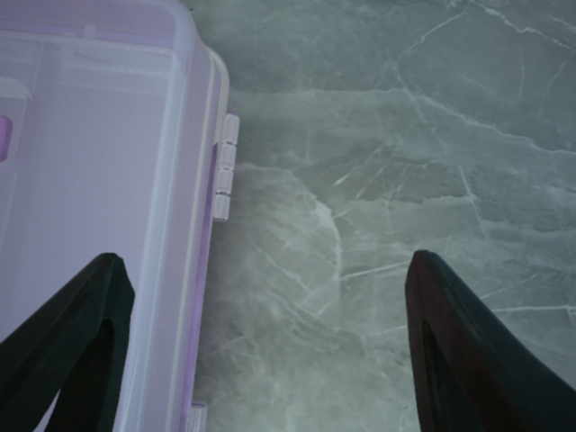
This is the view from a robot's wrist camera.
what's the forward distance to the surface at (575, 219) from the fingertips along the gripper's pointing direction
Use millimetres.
151mm
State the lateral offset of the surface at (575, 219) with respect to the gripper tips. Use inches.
Right by 7.8in
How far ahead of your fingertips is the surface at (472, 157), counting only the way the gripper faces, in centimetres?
18.4cm
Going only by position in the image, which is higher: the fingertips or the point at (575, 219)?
The point at (575, 219)
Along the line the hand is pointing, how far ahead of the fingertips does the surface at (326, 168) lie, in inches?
6.8in
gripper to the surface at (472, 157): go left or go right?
Right
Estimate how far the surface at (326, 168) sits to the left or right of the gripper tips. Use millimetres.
Right by 30mm
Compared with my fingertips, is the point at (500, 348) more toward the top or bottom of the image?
Bottom
